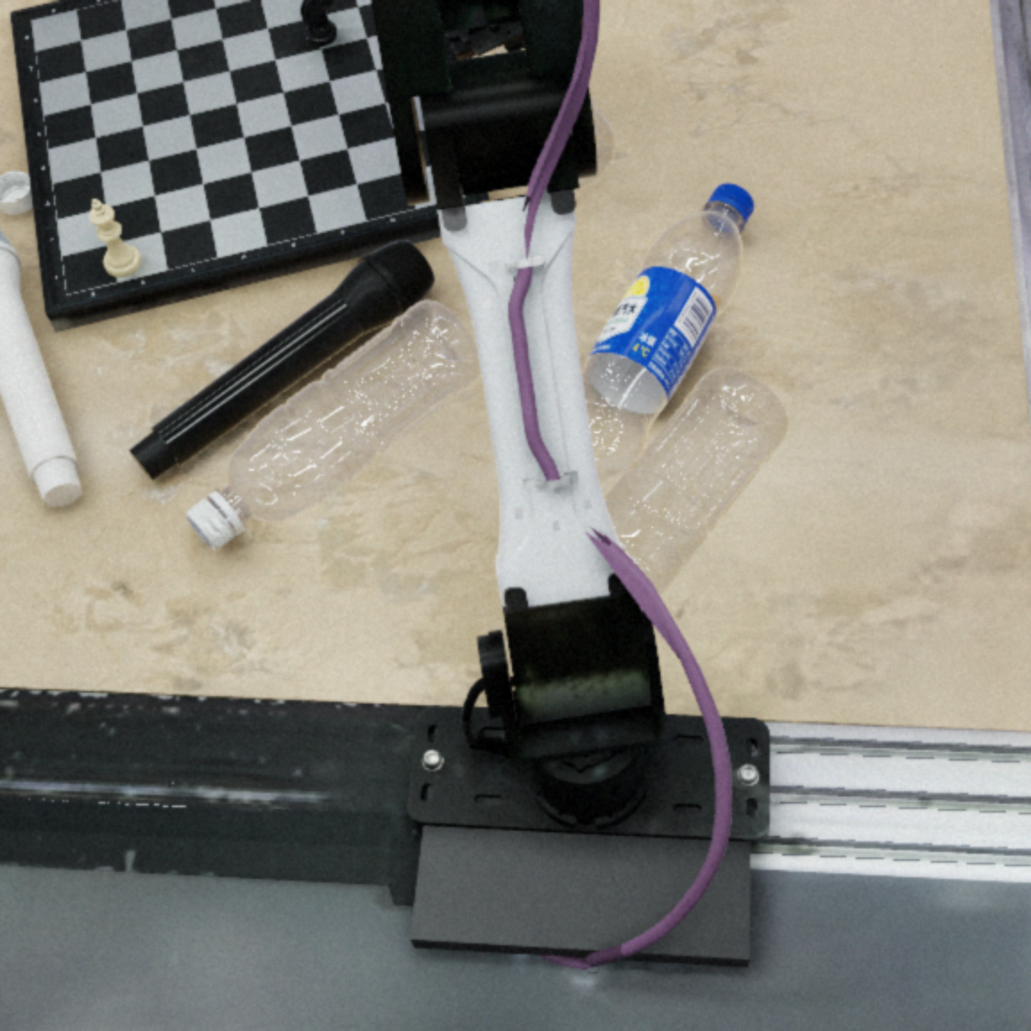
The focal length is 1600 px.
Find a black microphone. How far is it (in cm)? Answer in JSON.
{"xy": [405, 278], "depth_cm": 106.3}
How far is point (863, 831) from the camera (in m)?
0.88
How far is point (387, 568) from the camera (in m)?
1.00
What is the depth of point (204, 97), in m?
1.19
